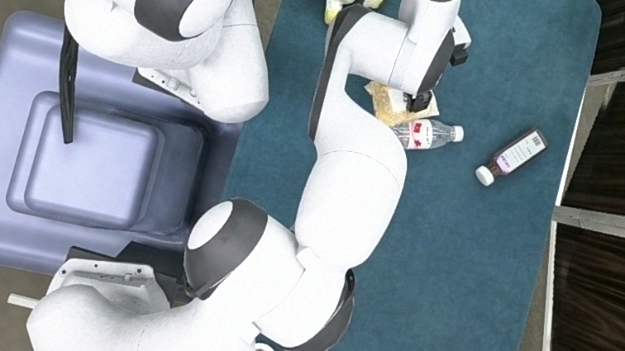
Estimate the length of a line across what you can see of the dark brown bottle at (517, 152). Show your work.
Real size ~ 14.1 cm
Endpoints: (490, 172), (543, 135)
Apparent size = sqrt((543 - 490)**2 + (172 - 135)**2) = 65 px
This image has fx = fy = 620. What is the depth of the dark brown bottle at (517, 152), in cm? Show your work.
Distance from the camera = focal length * real size / apparent size = 620 * 14.1 / 65 = 134.5 cm
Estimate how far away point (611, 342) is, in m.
1.78
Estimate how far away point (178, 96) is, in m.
1.20
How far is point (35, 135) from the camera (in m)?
1.22
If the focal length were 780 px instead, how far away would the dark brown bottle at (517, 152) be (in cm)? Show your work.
Distance from the camera = focal length * real size / apparent size = 780 * 14.1 / 65 = 169.2 cm
